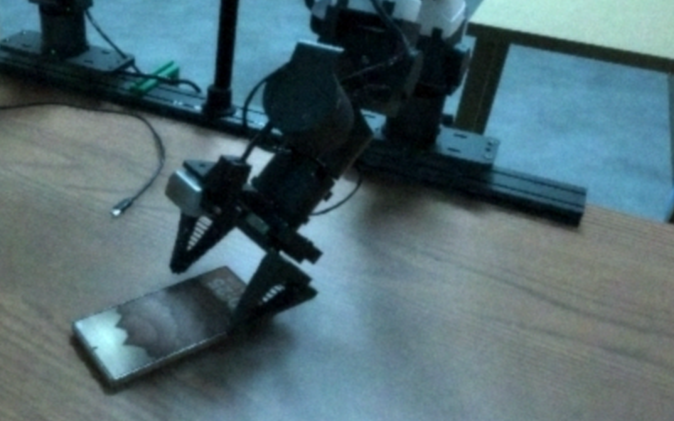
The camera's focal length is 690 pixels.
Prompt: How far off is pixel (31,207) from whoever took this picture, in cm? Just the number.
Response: 70.3

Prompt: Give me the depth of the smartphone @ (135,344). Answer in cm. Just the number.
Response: 54.6

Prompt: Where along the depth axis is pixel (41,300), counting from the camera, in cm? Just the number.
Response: 58.6

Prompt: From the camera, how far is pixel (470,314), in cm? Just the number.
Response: 66.1

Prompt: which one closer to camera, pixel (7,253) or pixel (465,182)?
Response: pixel (7,253)

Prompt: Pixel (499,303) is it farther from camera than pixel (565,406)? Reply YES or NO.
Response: YES

